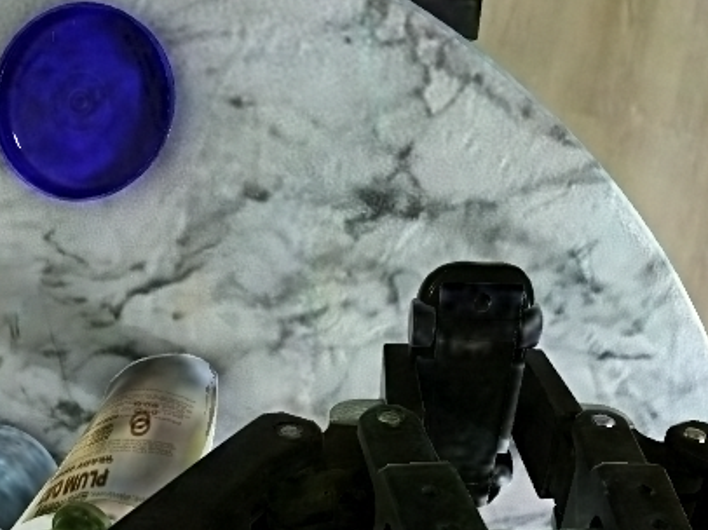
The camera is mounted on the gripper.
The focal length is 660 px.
- gripper-frame offset to the blue round lid at (117, 101): 13 cm to the left, 7 cm up and 12 cm forward
